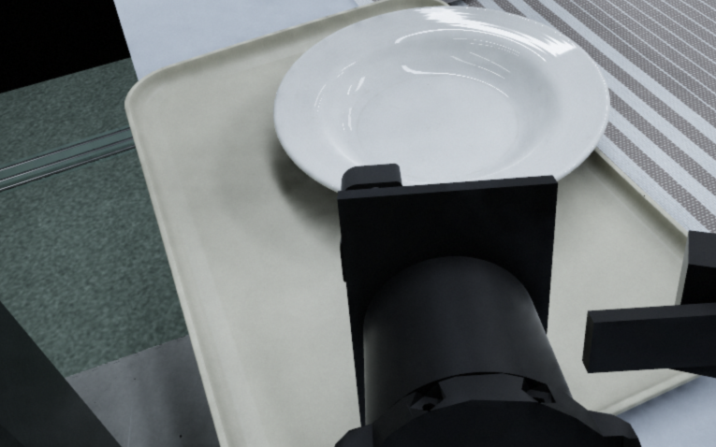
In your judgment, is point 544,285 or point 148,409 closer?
point 544,285

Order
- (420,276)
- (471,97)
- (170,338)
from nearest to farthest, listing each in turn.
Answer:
1. (420,276)
2. (471,97)
3. (170,338)

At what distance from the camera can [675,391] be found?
312mm

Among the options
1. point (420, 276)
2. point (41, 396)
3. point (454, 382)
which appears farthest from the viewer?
point (41, 396)

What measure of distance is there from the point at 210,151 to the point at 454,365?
1.090 ft

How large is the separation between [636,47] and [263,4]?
1.050 ft

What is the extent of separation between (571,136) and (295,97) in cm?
17.7

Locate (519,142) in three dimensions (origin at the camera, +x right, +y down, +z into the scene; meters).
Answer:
(0.103, -0.052, 0.416)

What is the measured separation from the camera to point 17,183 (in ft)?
4.876

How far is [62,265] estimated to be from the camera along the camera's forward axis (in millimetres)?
1325

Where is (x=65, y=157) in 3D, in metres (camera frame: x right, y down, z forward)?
(-0.686, -0.154, 1.524)

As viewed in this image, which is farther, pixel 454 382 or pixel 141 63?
pixel 141 63

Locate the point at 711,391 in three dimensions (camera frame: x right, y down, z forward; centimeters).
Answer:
(16.8, 8.0, 31.0)

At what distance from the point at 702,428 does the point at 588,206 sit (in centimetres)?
13.9

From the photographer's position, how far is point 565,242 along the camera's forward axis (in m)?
0.371

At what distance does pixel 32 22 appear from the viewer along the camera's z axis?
1664mm

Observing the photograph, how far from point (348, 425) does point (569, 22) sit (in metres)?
0.381

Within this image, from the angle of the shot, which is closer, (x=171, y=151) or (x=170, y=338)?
(x=171, y=151)

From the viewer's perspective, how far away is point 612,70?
0.480 m

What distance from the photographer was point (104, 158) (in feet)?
5.029

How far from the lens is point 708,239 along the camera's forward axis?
212 millimetres

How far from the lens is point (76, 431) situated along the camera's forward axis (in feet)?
1.794

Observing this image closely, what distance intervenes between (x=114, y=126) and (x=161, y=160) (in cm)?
127.7
